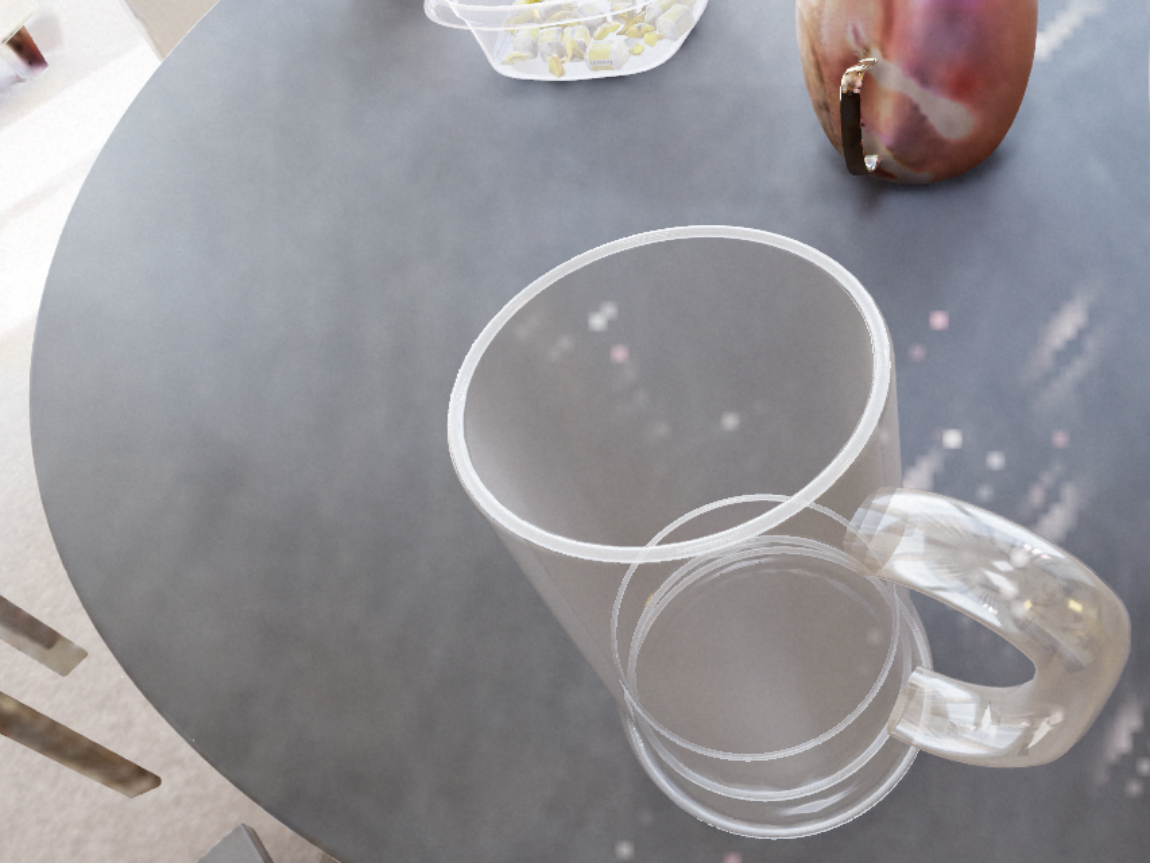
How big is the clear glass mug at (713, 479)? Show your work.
True size ≈ 15.4 cm
Opposite edges: (544, 274), (942, 757)
Size in pixels = sqrt((942 - 544)^2 + (757 - 274)^2) = 626 px
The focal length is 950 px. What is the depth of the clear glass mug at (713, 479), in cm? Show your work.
Distance from the camera = focal length * true size / size in pixels = 950 * 15.4 / 626 = 23.4 cm
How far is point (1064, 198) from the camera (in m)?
0.41
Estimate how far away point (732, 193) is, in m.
0.46
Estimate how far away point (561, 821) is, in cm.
28.9
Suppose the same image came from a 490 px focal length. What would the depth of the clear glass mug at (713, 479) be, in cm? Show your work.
Distance from the camera = focal length * true size / size in pixels = 490 * 15.4 / 626 = 12.1 cm
